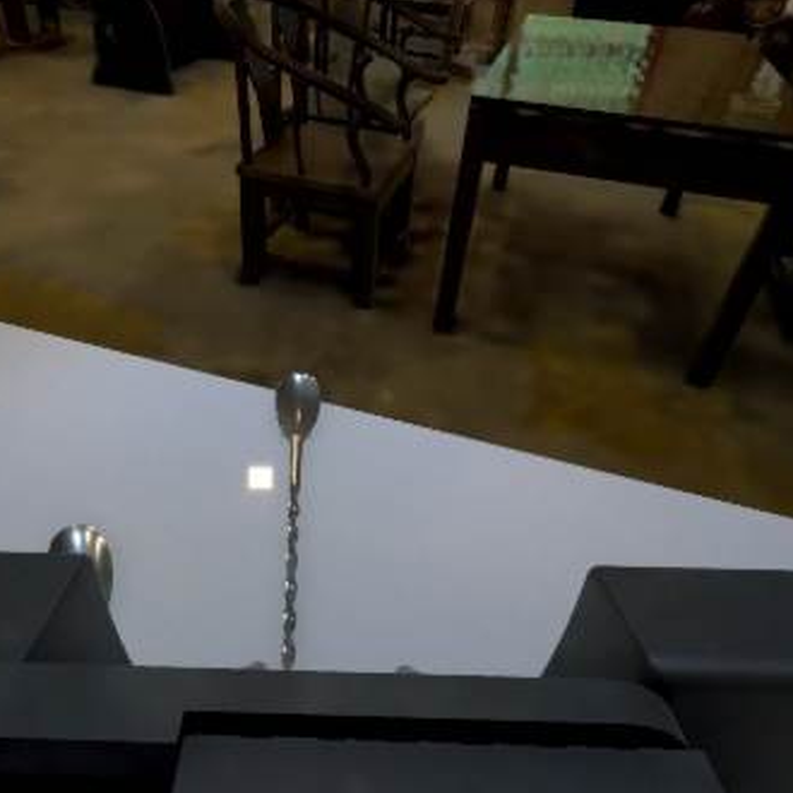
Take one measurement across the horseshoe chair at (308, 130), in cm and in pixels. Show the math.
Actual size: about 88.2 cm
Endpoints: (274, 266), (337, 17)
Size in pixels = sqrt((337 - 274)^2 + (266 - 17)^2) = 257 px
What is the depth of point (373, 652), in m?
0.20
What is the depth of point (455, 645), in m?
0.20
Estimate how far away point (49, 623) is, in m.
0.04
